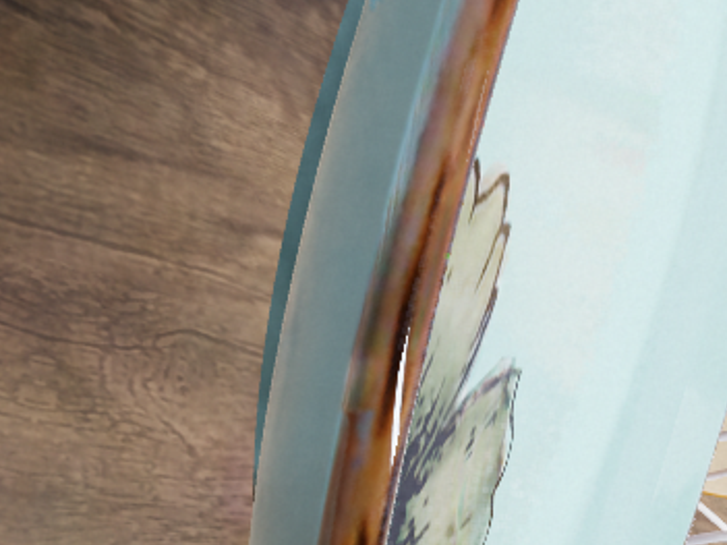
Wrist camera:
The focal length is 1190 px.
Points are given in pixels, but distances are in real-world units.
Say how far the spot at (709,380) is from the spot at (208,123). Answer in a sentence. The spot at (709,380) and the spot at (208,123) are 15.1 cm apart.
I'd like the distance from the camera to the spot at (371,110). Answer in a sentence. The range from the camera to the spot at (371,110) is 6.5 cm.
Which is the far one, the spot at (315,488) or the spot at (164,510)? Answer in a sentence. Comparing how far the spot at (315,488) and the spot at (164,510) are from the camera, the farther is the spot at (164,510).
